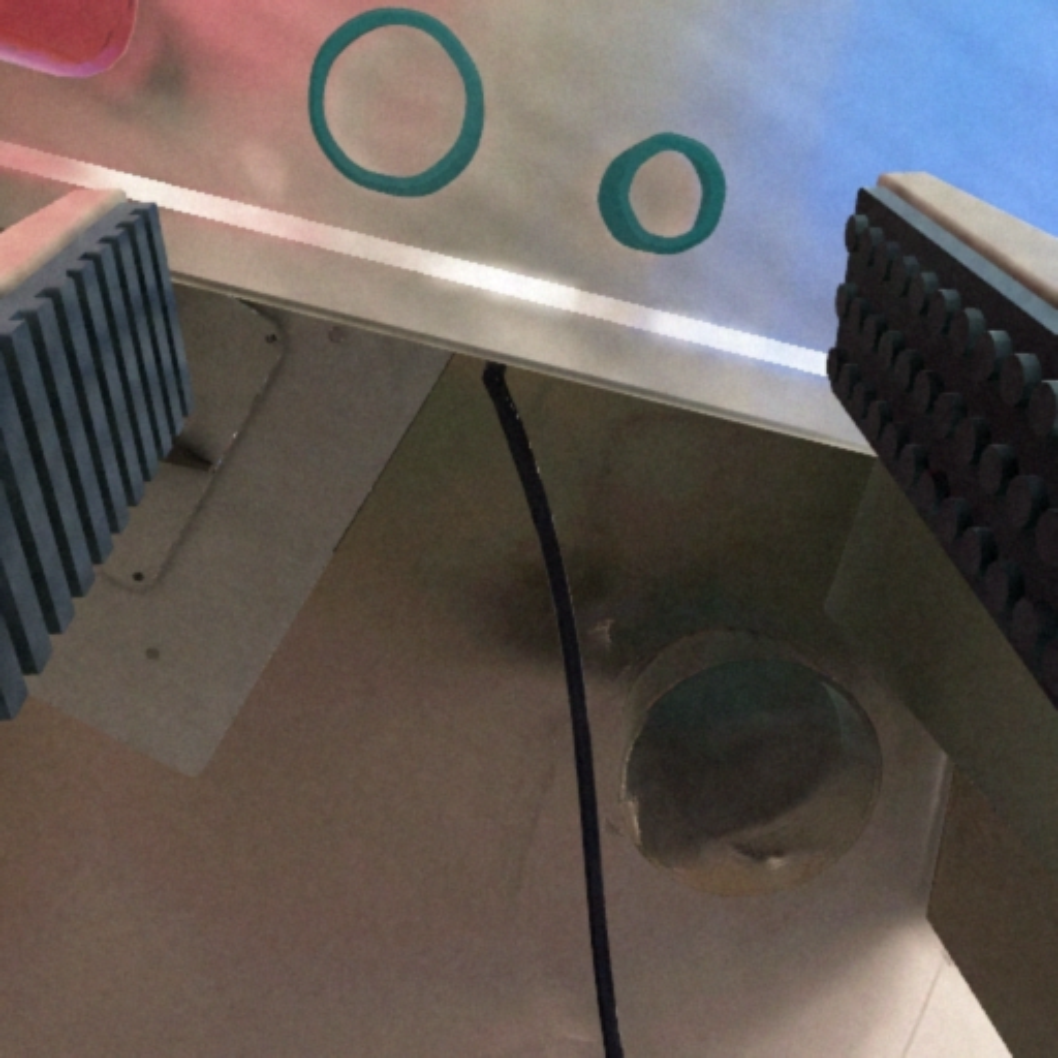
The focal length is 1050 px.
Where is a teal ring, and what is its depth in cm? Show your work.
Pixel: (455, 158)
Opposite edges: (308, 102), (483, 102)
Apparent size = 483 - 308 = 175 px
Real size ≈ 3.5 cm
Distance from the camera = focal length × real size / apparent size = 1050 × 3.5 / 175 = 21.0 cm
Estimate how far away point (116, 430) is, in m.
0.079
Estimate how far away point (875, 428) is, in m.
0.086
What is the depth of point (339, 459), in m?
0.876
